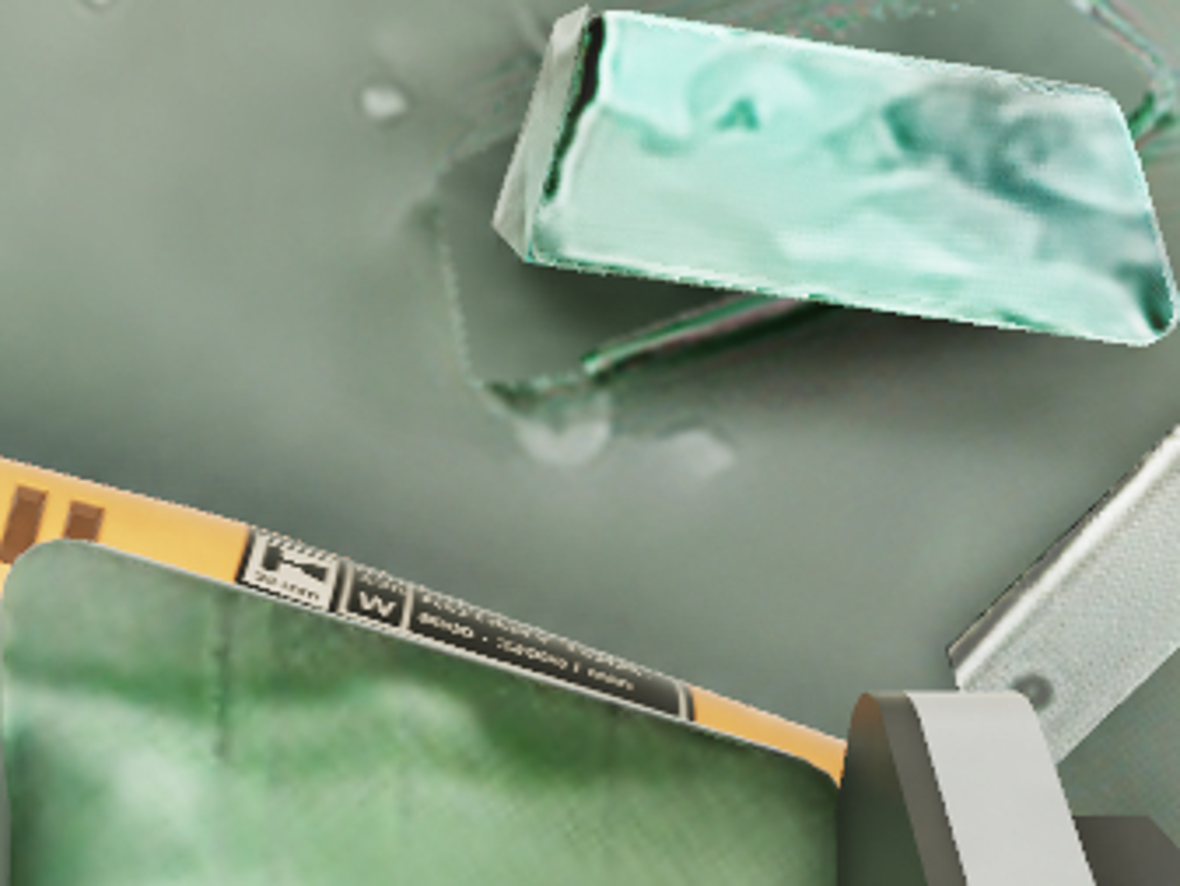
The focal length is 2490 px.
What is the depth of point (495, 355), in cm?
26.8
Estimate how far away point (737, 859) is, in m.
0.115
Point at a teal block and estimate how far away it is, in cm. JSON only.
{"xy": [926, 159], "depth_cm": 23.6}
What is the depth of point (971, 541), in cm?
27.1
